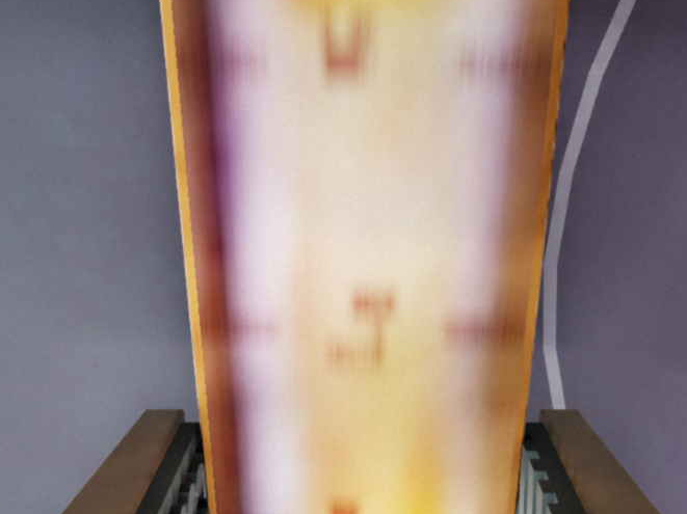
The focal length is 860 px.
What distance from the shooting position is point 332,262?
0.078 meters

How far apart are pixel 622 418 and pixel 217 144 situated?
0.077m

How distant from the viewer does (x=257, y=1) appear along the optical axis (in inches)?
2.63

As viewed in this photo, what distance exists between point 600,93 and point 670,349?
0.038m

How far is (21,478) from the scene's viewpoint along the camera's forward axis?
0.131 metres

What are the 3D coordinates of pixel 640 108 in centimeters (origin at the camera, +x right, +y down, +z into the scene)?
(3.5, -1.8, 10.1)

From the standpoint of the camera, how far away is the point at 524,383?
0.274 ft

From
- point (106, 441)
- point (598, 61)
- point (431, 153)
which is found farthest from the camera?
point (106, 441)

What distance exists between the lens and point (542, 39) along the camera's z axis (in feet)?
0.221

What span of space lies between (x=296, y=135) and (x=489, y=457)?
3.9cm

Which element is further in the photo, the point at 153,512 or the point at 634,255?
the point at 634,255

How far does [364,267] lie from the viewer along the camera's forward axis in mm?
78

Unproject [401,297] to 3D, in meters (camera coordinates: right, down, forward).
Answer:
(0.005, 0.004, 0.079)

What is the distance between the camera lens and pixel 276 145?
0.238 feet

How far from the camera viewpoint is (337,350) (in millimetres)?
82

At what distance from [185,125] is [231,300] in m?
0.017

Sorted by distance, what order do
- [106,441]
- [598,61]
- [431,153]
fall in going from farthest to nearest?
1. [106,441]
2. [598,61]
3. [431,153]

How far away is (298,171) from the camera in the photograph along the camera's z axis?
0.074 m

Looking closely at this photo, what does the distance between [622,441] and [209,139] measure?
3.20 inches

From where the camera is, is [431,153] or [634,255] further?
[634,255]

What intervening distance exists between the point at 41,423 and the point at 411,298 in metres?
0.071

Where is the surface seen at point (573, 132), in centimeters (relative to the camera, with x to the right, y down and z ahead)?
(2.7, -1.5, 10.2)
